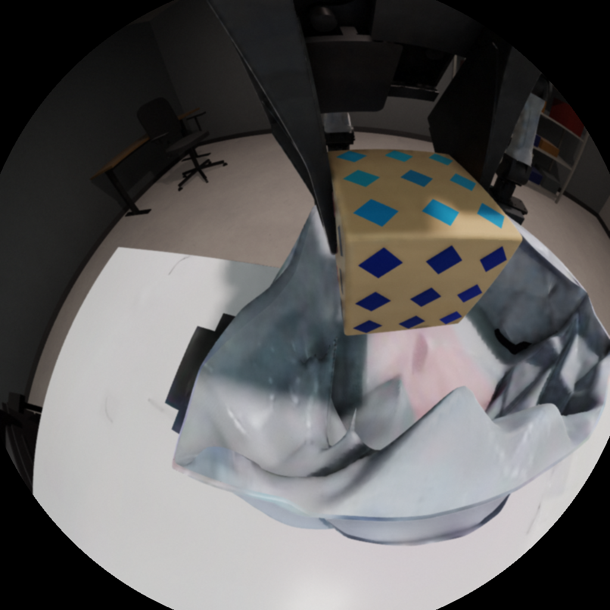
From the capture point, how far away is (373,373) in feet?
0.633

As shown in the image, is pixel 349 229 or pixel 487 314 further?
pixel 487 314

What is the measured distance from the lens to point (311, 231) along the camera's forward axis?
18.2cm

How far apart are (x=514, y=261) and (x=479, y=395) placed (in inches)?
5.63

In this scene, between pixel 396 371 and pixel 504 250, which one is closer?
pixel 504 250

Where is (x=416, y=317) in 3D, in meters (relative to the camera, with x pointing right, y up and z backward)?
(0.045, -0.005, -0.085)

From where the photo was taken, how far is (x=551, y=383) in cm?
9.5

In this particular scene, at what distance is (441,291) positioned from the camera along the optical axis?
6.9 cm

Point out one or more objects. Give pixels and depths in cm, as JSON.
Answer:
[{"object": "tan patterned cube", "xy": [398, 223], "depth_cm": 5.2}]

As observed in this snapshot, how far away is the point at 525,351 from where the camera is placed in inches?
6.35

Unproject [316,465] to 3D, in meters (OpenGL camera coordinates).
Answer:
(0.006, -0.088, -0.104)

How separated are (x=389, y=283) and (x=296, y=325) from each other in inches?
3.96

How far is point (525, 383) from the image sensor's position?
13.1cm

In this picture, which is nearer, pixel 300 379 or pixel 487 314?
pixel 300 379

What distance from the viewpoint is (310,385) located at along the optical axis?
0.141 meters

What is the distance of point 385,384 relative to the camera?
0.182 m

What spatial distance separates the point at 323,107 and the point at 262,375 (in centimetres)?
15.3

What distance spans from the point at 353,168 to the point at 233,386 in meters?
0.119
